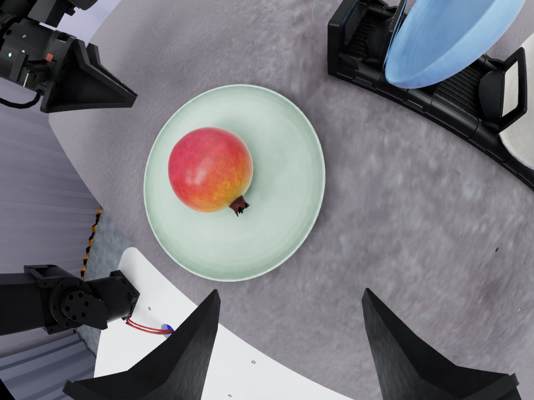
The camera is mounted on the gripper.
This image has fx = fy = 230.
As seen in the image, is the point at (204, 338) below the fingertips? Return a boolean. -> true
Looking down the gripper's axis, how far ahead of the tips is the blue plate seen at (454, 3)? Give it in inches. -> about 5 inches
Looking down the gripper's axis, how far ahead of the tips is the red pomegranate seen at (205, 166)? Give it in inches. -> about 3 inches
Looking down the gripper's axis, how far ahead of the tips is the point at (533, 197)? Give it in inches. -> about 3 inches
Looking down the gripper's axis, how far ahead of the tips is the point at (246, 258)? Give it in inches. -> about 4 inches
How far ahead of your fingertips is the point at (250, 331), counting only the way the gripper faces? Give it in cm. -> about 6 centimeters
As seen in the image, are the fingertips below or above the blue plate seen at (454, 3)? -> below
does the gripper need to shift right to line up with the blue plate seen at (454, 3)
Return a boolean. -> true
